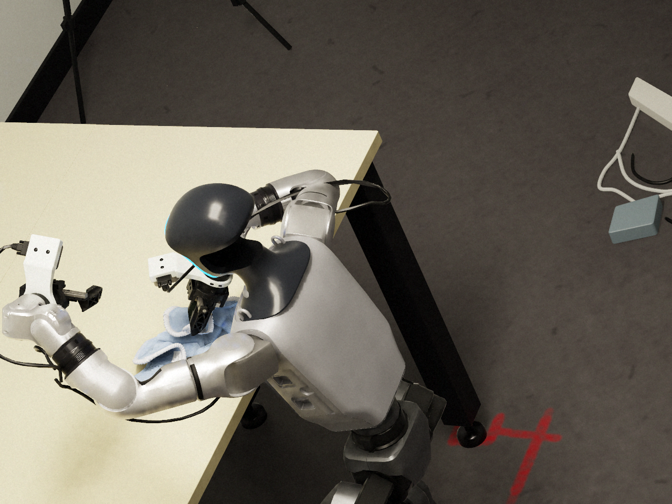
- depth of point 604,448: 5.04 m
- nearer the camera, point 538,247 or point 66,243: point 66,243
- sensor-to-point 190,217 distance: 3.92 m
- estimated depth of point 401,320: 4.93 m
